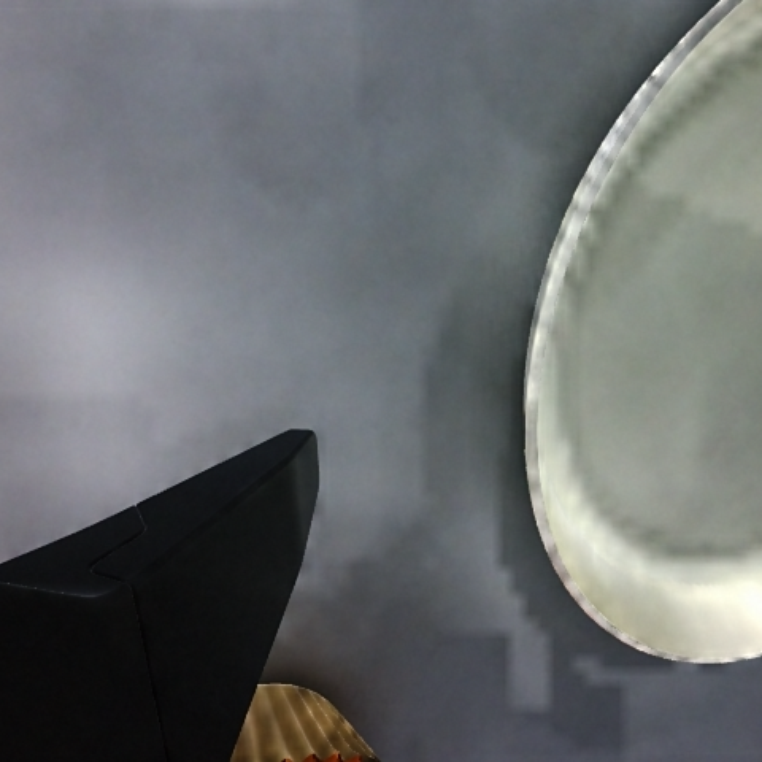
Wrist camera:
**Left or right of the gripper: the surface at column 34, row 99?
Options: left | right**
left

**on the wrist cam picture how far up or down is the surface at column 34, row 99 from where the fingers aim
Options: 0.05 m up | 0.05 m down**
0.05 m up

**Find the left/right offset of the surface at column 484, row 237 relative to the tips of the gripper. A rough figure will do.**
0.01 m to the left

